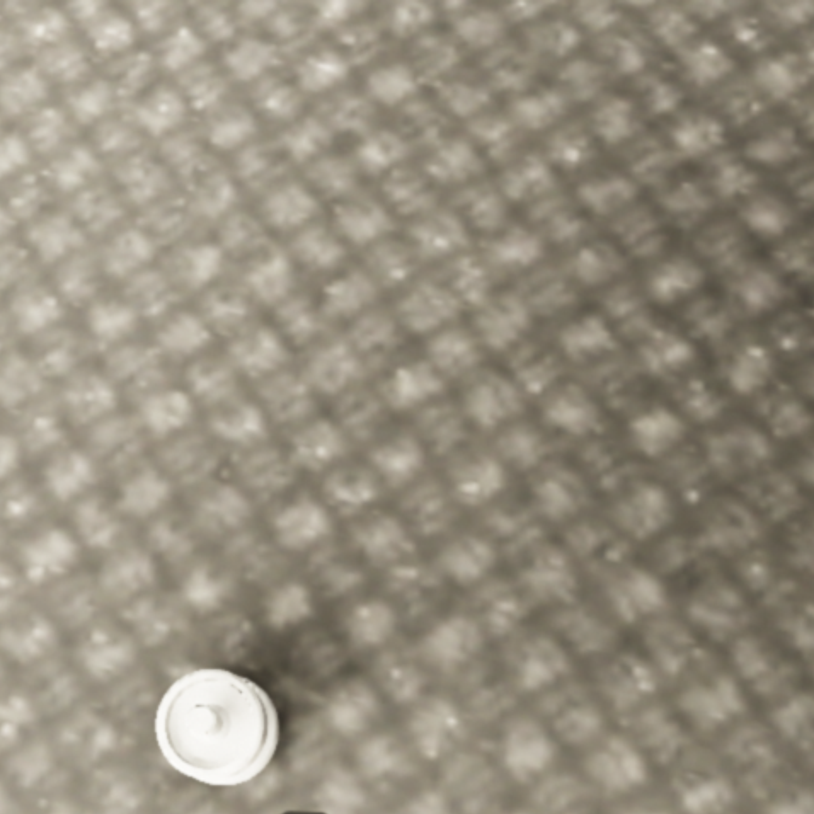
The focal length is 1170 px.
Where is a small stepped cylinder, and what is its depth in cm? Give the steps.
Location: (201, 707)
Edges: (192, 776), (242, 678)
Span in pixels = √((242 − 192)² + (776 − 678)²) = 110 px
Physical span ≈ 1.3 cm
Distance from the camera = focal length × physical span ÷ span in pixels = 1170 × 1.3 ÷ 110 = 13.8 cm
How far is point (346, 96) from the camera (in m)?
0.183
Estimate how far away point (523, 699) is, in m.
0.158
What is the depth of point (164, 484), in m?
0.169
